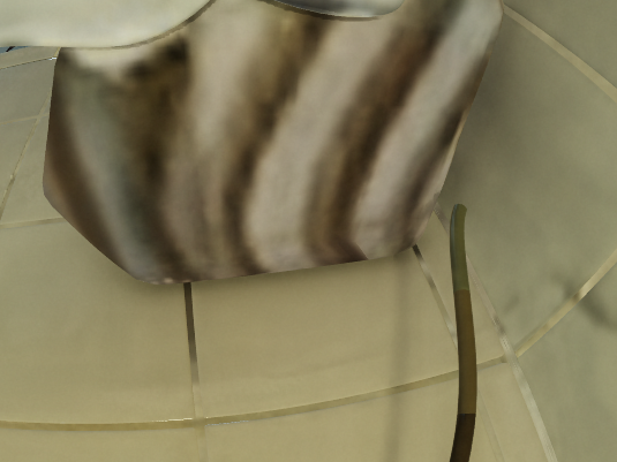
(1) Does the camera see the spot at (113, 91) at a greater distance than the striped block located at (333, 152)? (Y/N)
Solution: N
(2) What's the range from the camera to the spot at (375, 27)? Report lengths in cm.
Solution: 10.0 cm
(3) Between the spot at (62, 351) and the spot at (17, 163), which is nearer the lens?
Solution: the spot at (62, 351)
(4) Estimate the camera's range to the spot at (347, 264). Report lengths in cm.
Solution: 18.8 cm
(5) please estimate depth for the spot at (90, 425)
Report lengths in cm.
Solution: 12.7 cm
